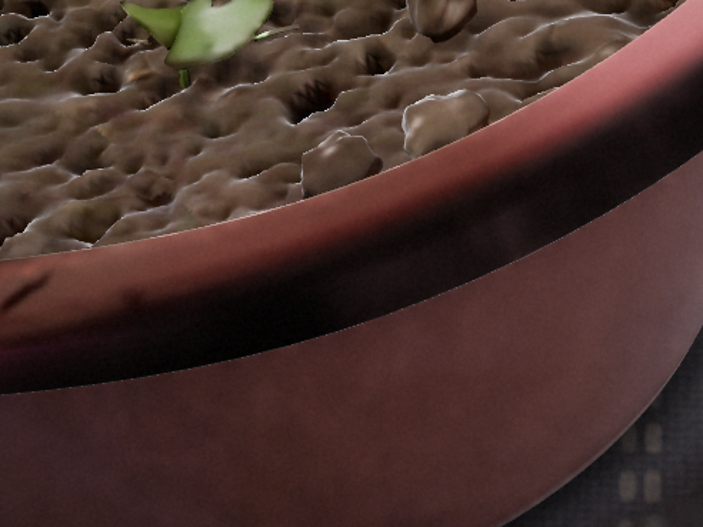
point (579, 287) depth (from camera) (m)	0.244
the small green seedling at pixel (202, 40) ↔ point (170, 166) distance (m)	0.029
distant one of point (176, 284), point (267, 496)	point (267, 496)
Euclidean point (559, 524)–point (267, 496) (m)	0.073
